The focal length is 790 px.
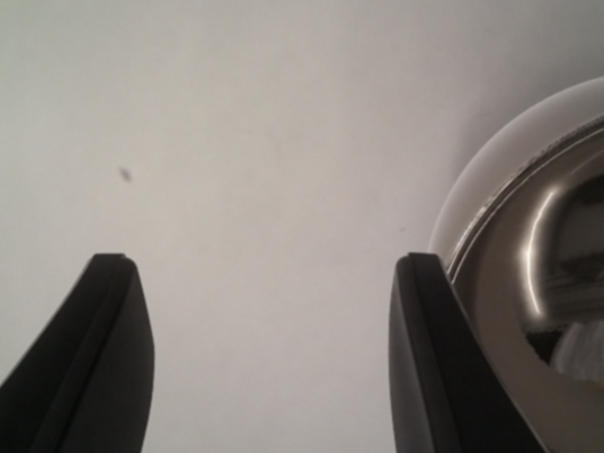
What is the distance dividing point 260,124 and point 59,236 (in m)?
0.07

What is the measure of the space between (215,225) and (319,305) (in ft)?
0.15

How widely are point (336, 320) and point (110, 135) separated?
0.10 metres

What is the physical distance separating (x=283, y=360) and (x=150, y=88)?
0.11 meters

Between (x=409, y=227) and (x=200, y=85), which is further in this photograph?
(x=409, y=227)

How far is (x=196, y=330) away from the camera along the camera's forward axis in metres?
0.27

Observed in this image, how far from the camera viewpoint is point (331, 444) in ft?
0.97

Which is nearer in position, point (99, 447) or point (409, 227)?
point (99, 447)

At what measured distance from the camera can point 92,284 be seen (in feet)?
0.33

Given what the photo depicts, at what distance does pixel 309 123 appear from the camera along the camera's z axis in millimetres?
233

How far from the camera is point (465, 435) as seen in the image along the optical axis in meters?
0.08

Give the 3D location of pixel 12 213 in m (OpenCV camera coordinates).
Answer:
(-0.088, -0.004, 0.241)

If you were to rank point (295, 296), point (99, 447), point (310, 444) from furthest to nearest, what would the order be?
point (310, 444) → point (295, 296) → point (99, 447)

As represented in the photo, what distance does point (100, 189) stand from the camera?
0.786 feet

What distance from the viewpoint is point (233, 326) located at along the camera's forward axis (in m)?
0.27

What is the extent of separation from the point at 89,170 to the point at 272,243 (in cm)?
6.0

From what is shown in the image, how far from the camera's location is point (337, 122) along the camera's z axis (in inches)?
9.21

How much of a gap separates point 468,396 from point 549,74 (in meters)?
0.17

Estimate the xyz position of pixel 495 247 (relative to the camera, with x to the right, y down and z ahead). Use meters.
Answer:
(0.059, 0.006, 0.239)

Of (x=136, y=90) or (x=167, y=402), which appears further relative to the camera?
(x=167, y=402)

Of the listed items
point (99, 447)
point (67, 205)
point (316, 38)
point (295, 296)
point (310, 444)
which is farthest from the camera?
point (310, 444)

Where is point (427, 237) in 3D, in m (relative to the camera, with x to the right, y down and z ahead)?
(0.041, 0.003, 0.255)

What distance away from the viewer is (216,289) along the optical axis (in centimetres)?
26.0
